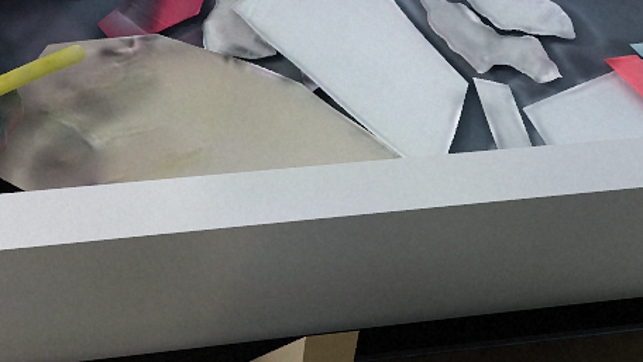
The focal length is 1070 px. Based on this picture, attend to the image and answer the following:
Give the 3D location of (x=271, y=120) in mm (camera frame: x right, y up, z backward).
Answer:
(-35, 42, -740)

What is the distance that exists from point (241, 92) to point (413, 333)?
0.204 meters

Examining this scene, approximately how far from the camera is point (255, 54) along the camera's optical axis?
30.27 inches

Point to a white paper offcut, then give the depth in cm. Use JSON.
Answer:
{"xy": [348, 16], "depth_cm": 79.0}

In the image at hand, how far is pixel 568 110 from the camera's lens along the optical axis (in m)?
0.791

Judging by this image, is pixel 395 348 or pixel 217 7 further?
pixel 217 7

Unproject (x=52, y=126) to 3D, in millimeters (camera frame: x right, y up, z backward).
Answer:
(-177, 36, -703)

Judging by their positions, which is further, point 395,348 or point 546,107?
point 546,107

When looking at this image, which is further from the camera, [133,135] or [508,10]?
[508,10]

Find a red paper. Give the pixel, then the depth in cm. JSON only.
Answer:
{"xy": [136, 16], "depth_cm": 77.0}

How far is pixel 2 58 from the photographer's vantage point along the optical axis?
74.6cm

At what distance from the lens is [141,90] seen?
72.6 cm

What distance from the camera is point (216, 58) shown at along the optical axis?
748 millimetres

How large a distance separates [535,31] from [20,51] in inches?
14.99

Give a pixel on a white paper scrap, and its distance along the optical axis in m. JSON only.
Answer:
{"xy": [508, 7], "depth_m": 0.815}

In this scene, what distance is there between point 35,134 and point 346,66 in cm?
22.2

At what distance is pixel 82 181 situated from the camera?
69.3cm

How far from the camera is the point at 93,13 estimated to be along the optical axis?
2.533 feet

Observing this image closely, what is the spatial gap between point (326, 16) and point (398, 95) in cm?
8.2

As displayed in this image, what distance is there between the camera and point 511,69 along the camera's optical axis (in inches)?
31.59
